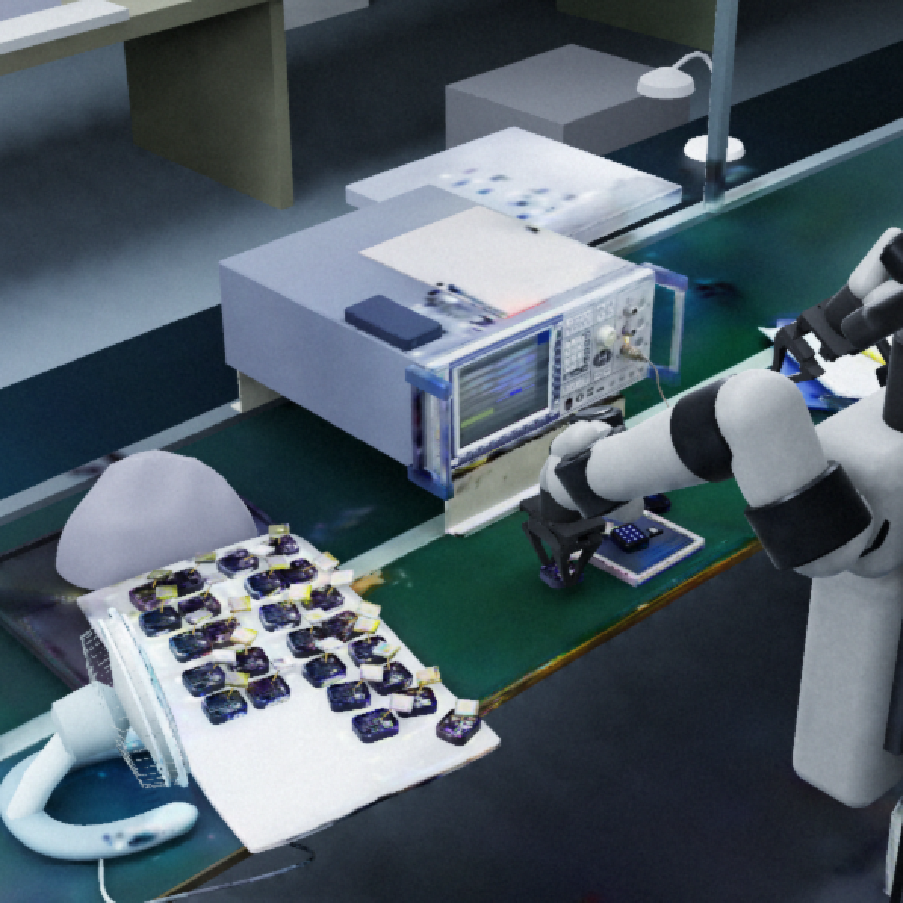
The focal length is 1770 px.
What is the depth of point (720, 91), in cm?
318.3
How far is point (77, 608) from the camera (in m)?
2.309
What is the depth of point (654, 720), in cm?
318.7
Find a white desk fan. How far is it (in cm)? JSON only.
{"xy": [132, 722], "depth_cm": 191.0}
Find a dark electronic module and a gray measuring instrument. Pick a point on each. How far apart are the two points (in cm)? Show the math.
Dark electronic module: at (338, 695), depth: about 209.9 cm
Gray measuring instrument: at (448, 380), depth: about 227.8 cm
Gap across the image: about 40.7 cm
Depth gap = 227.8 - 209.9 = 17.9 cm
Straight-line distance = sqrt(gap across the image^2 + depth gap^2) = sqrt(40.7^2 + 17.9^2) = 44.5 cm
